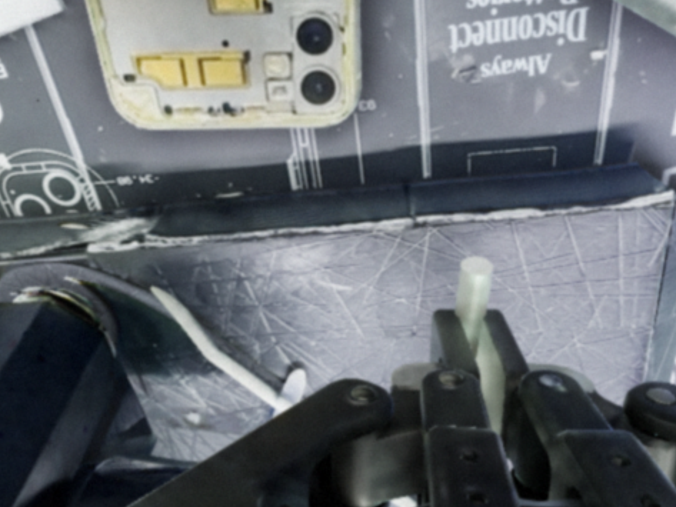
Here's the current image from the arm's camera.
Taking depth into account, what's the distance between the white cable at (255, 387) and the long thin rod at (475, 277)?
Approx. 96 mm.
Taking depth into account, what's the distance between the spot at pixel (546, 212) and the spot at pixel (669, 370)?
Approx. 92 mm.
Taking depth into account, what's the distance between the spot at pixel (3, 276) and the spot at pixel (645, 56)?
Approx. 209 mm.
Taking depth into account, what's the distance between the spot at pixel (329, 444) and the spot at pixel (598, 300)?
Approx. 118 mm.
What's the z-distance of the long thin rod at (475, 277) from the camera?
Approx. 150 mm.
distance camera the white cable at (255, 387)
Approx. 212 mm.
